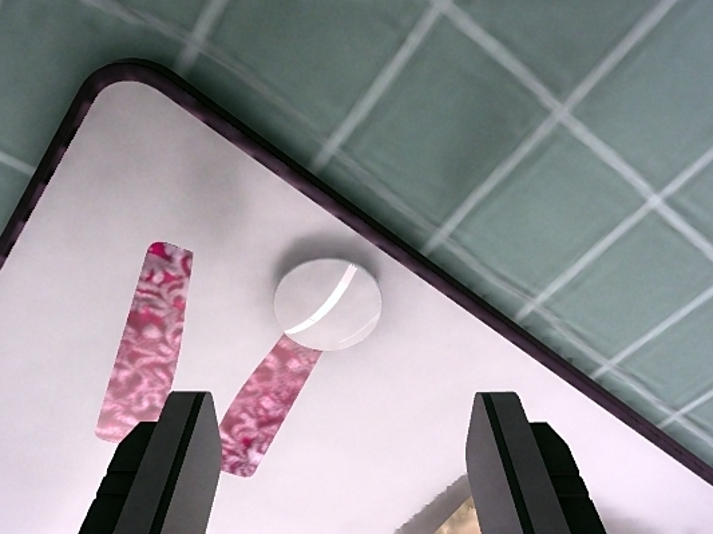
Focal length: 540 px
(1) Does the spot at (471, 265) lie left or right of the jaws?
(A) right
(B) left
Solution: A
(2) What distance lies between the mottled pink strip @ (167, 281) and the tips of the gripper?
(A) 2.9 in
(B) 12.5 in
(C) 6.0 in
(D) 1.4 in
Solution: A
(3) I need to know which of the spot at (582, 12) and the round white disc is closer to the gripper fingertips.
(A) the round white disc
(B) the spot at (582, 12)
Solution: A
